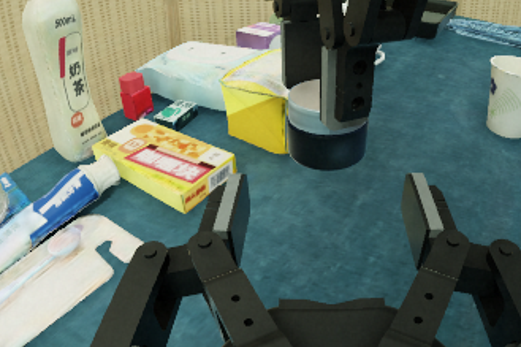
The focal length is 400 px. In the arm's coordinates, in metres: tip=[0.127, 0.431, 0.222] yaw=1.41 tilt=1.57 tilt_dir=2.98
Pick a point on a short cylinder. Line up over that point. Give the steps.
Short cylinder: at (347, 148)
Going straight down, the gripper lands at: (321, 338)
Error right in the picture ≈ 0.011 m
Error up in the picture ≈ 0.025 m
Picture right, in the arm's axes = (cos(yaw), sin(yaw)) = (cos(1.41), sin(1.41)) = (0.160, 0.987)
Picture up, in the arm's axes = (-sin(yaw), cos(yaw)) = (-0.987, 0.160)
Move = error right × picture right + error up × picture up = 0.011 × (0.160, 0.987) + 0.025 × (-0.987, 0.160) = (-0.023, 0.015) m
Target = tip + move = (0.127, 0.431) + (-0.023, 0.015) = (0.104, 0.446) m
Distance to move = √((-0.023)² + 0.015²) = 0.027 m
Lined up to begin with (within 0.02 m)? 0.027 ≥ 0.02, so no
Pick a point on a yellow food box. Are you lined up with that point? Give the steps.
Yellow food box: at (136, 144)
Going straight down, the gripper lands at: (321, 338)
Error right in the picture ≈ -0.191 m
Error up in the picture ≈ 0.198 m
Picture right, in the arm's axes = (cos(yaw), sin(yaw)) = (cos(1.41), sin(1.41)) = (0.160, 0.987)
Picture up, in the arm's axes = (-sin(yaw), cos(yaw)) = (-0.987, 0.160)
Move = error right × picture right + error up × picture up = -0.191 × (0.160, 0.987) + 0.198 × (-0.987, 0.160) = (-0.226, -0.157) m
Target = tip + move = (0.127, 0.431) + (-0.226, -0.157) = (-0.099, 0.274) m
Distance to move = √((-0.226)² + (-0.157)²) = 0.275 m
Lined up (within 0.02 m)? 0.275 ≥ 0.02, so no
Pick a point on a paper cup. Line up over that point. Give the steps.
Paper cup: at (509, 97)
Going straight down, the gripper lands at: (321, 338)
Error right in the picture ≈ 0.218 m
Error up in the picture ≈ 0.253 m
Picture right, in the arm's axes = (cos(yaw), sin(yaw)) = (cos(1.41), sin(1.41)) = (0.160, 0.987)
Picture up, in the arm's axes = (-sin(yaw), cos(yaw)) = (-0.987, 0.160)
Move = error right × picture right + error up × picture up = 0.218 × (0.160, 0.987) + 0.253 × (-0.987, 0.160) = (-0.215, 0.256) m
Target = tip + move = (0.127, 0.431) + (-0.215, 0.256) = (-0.088, 0.687) m
Distance to move = √((-0.215)² + 0.256²) = 0.334 m
Lined up to begin with (within 0.02 m)? 0.334 ≥ 0.02, so no
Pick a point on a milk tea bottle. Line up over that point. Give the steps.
Milk tea bottle: at (62, 32)
Going straight down, the gripper lands at: (321, 338)
Error right in the picture ≈ -0.258 m
Error up in the picture ≈ 0.209 m
Picture right, in the arm's axes = (cos(yaw), sin(yaw)) = (cos(1.41), sin(1.41)) = (0.160, 0.987)
Picture up, in the arm's axes = (-sin(yaw), cos(yaw)) = (-0.987, 0.160)
Move = error right × picture right + error up × picture up = -0.258 × (0.160, 0.987) + 0.209 × (-0.987, 0.160) = (-0.248, -0.221) m
Target = tip + move = (0.127, 0.431) + (-0.248, -0.221) = (-0.121, 0.210) m
Distance to move = √((-0.248)² + (-0.221)²) = 0.332 m
Lined up to begin with (within 0.02 m)? 0.332 ≥ 0.02, so no
